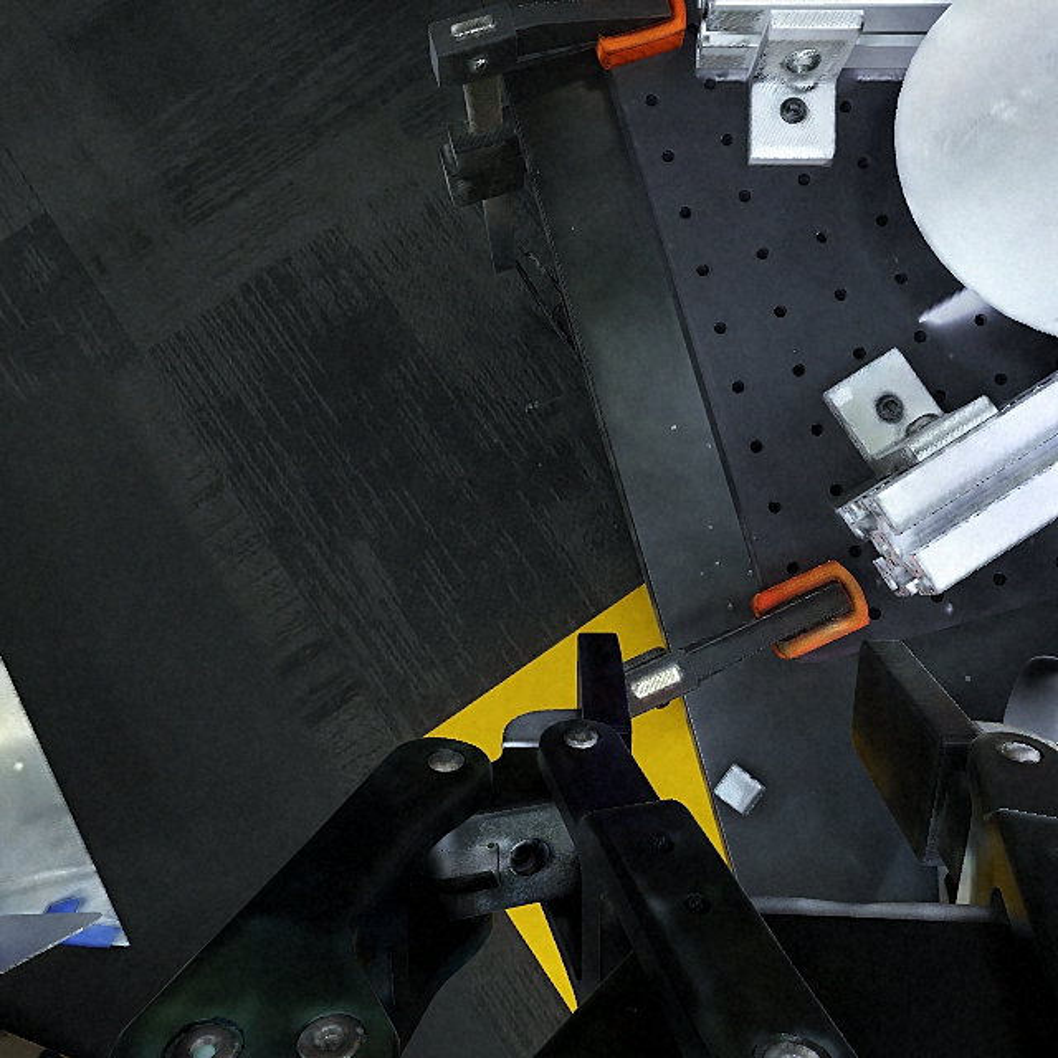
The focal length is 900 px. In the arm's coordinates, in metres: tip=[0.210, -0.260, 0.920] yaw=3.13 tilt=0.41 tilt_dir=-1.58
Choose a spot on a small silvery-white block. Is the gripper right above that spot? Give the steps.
Small silvery-white block: at (734, 794)
Where the gripper would land: (589, 637)
Offset right in the picture ≈ 0.037 m
Offset up in the picture ≈ -0.056 m
Picture right, in the arm's axes = (cos(yaw), sin(yaw)) = (cos(3.13), sin(3.13)) = (-1.000, 0.012)
Picture up, in the arm's axes = (-sin(yaw), cos(yaw)) = (-0.012, -1.000)
Move = offset right · picture right + offset up · picture up = 0.037 · (-1.000, 0.012) + (-0.056) · (-0.012, -1.000) = (-0.036, 0.056) m
Target = tip + move = (0.210, -0.260) + (-0.036, 0.056) = (0.174, -0.204) m
Length of the move = √((-0.036)² + 0.056²) = 0.067 m
Lined up (within 0.02 m)? 0.067 ≥ 0.02, so no
